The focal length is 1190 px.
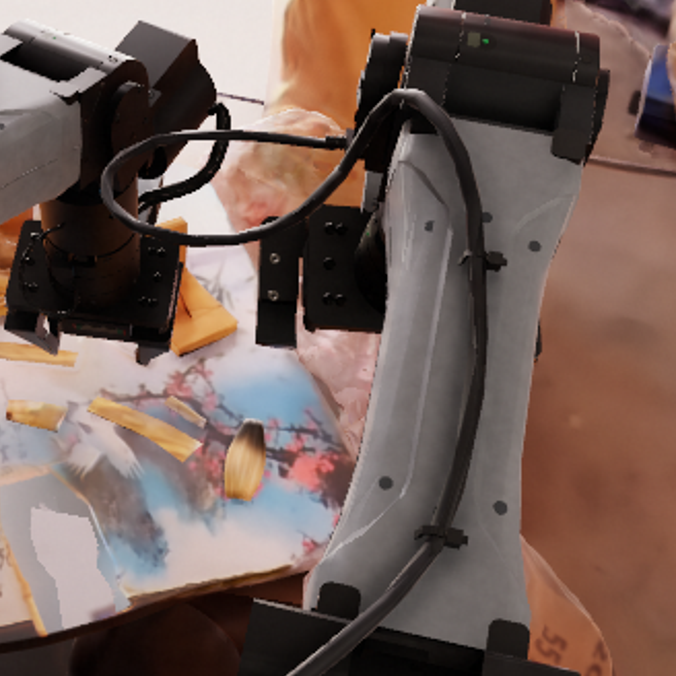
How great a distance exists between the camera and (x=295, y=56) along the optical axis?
188.1cm

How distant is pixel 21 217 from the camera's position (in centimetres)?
115.9

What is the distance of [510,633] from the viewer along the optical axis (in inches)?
12.99

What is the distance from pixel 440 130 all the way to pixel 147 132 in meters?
0.263

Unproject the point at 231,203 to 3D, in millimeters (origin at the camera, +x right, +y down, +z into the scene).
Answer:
(-136, -173, 1525)

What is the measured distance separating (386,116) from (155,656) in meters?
0.710

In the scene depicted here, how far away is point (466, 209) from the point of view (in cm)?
38.3

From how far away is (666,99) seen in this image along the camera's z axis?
2398 mm

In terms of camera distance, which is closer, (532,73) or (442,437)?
(442,437)

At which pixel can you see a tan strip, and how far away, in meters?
[34, 353], 1.059 meters

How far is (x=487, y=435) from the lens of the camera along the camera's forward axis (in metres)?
0.360

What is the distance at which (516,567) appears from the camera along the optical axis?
0.344 meters

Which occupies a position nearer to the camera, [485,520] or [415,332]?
[485,520]

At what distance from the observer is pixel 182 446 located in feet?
3.292

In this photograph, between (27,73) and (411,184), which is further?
(27,73)

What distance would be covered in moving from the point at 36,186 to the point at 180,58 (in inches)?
6.01

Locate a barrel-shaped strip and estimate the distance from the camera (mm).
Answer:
(252, 442), 1015 mm

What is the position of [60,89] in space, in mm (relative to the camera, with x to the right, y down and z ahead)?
(-130, -117, 552)

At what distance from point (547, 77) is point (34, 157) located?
0.798ft
